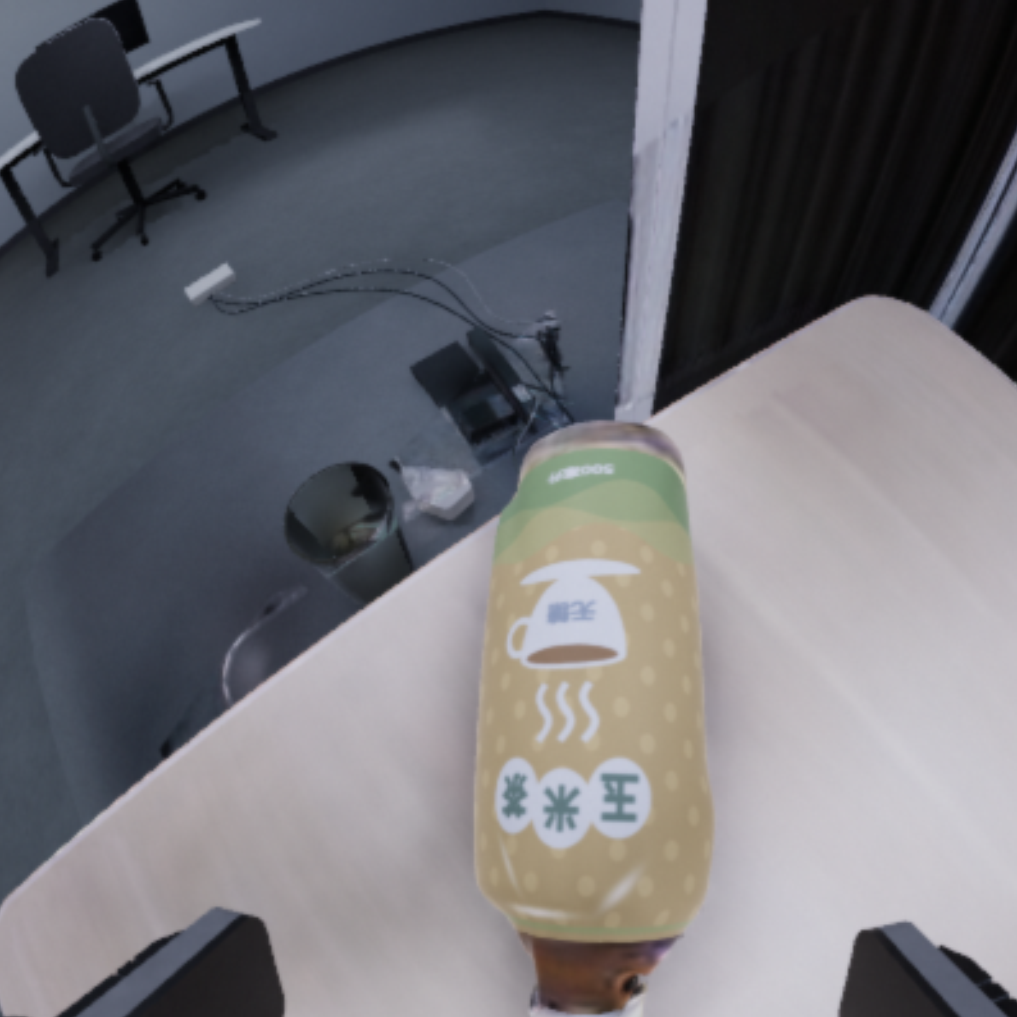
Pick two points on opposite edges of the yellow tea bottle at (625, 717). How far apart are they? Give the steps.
Physical span ≈ 6.4 cm
Opposite edges: (479, 717), (704, 717)
Apparent span = 704 - 479 = 225 px
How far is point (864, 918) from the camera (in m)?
0.166
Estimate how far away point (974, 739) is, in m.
0.195
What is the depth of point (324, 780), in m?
0.189
